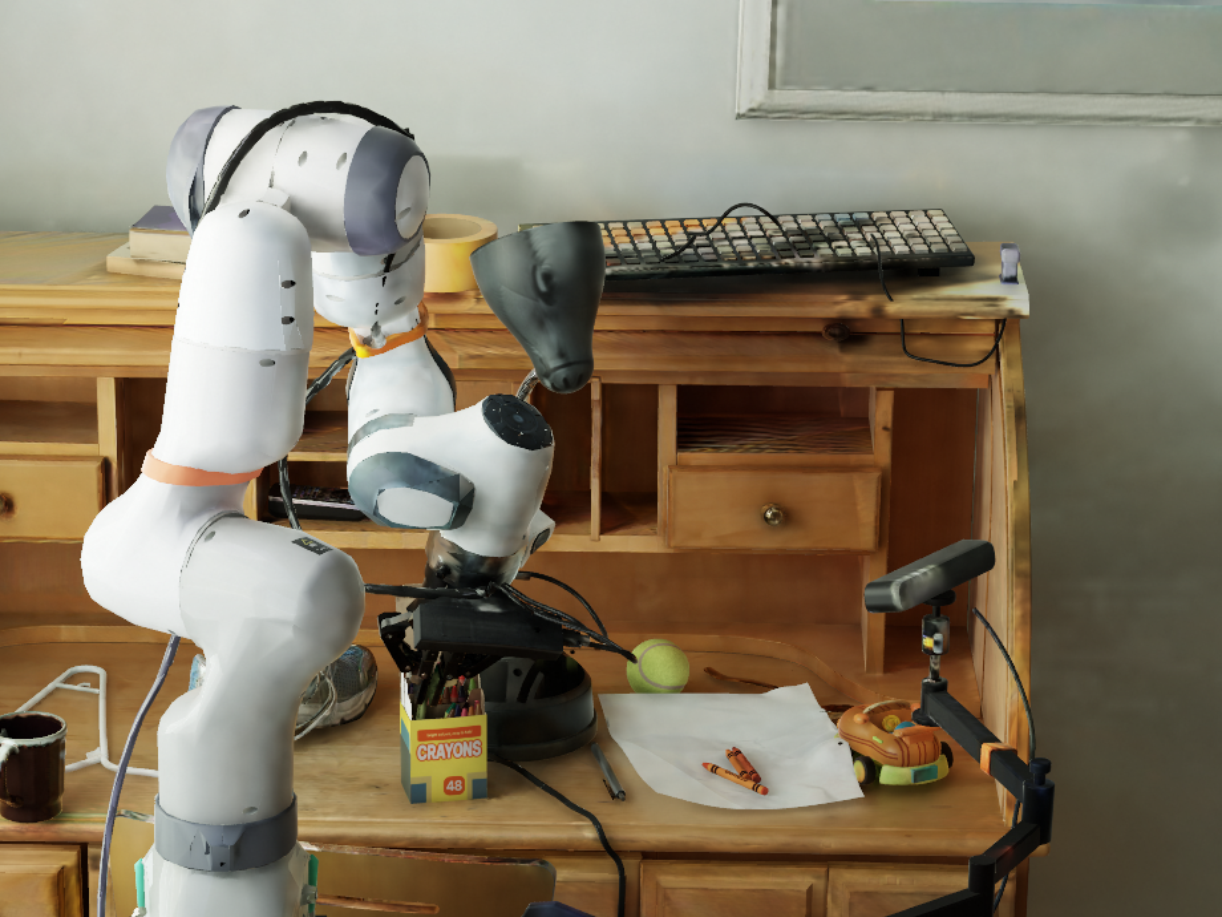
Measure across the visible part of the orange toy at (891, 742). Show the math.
Physical size ≈ 9.4 cm
Edges: (847, 742), (945, 742)
Apparent size = 945 - 847 = 98 px
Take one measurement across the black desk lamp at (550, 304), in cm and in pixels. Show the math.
Physical size ≈ 15.6 cm
Edges: (531, 228), (572, 391)
Apparent size = √((572 - 531)² + (391 - 228)²) = 168 px
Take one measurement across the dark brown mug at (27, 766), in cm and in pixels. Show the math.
Physical size ≈ 10.8 cm
Edges: (27, 711), (27, 823)
Apparent size = 823 - 711 = 112 px
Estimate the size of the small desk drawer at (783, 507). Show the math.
Physical size ≈ 20.9 cm
Edges: (666, 506), (879, 509)
Apparent size = √((879 - 666)² + (509 - 506)²) = 213 px
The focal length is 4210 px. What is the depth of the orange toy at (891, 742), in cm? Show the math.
Depth = focal length · physical size / apparent size = 4210 · 9.4 / 98 = 403.8 cm
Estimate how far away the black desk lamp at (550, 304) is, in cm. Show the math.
Depth = focal length · physical size / apparent size = 4210 · 15.6 / 168 = 390.9 cm
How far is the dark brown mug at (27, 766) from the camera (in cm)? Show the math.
Depth = focal length · physical size / apparent size = 4210 · 10.8 / 112 = 406.0 cm
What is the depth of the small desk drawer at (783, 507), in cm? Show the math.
Depth = focal length · physical size / apparent size = 4210 · 20.9 / 213 = 413.1 cm
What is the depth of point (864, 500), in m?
4.139
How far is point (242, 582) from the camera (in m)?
3.315
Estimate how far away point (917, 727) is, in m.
3.974
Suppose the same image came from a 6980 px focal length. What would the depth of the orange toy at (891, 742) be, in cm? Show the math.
Depth = focal length · physical size / apparent size = 6980 · 9.4 / 98 = 669.5 cm
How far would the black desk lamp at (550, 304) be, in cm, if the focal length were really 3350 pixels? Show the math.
Depth = focal length · physical size / apparent size = 3350 · 15.6 / 168 = 311.1 cm
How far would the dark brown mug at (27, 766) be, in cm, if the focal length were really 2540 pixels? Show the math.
Depth = focal length · physical size / apparent size = 2540 · 10.8 / 112 = 244.9 cm
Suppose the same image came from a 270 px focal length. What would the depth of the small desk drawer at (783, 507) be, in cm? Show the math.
Depth = focal length · physical size / apparent size = 270 · 20.9 / 213 = 26.5 cm
